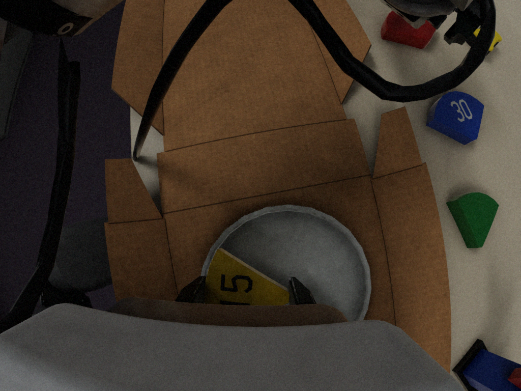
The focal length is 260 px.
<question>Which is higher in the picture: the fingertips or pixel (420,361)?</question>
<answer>The fingertips are higher in the picture.</answer>
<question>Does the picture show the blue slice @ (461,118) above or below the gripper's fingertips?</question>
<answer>In the picture, the blue slice @ (461,118) is above the gripper's fingertips.</answer>
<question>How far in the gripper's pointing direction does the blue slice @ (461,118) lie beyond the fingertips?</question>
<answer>About 9.0 centimeters.</answer>
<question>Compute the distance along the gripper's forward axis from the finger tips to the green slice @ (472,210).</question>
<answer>About 3.7 centimeters along the axis.</answer>
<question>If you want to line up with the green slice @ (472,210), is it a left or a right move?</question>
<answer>Right, as far as I can tell.</answer>
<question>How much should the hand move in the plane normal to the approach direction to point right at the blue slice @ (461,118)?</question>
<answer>Shift 18.9 centimeters to the right and 8.3 centimeters up.</answer>
